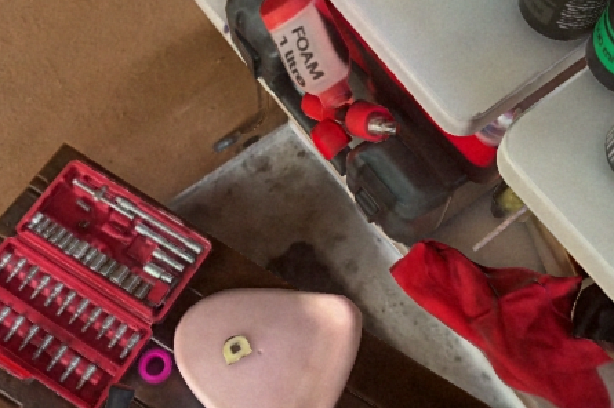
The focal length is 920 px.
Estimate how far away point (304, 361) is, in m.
1.146
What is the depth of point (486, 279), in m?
0.901
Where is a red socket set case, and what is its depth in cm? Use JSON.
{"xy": [61, 207], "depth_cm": 127.3}
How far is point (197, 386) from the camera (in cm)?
116.7
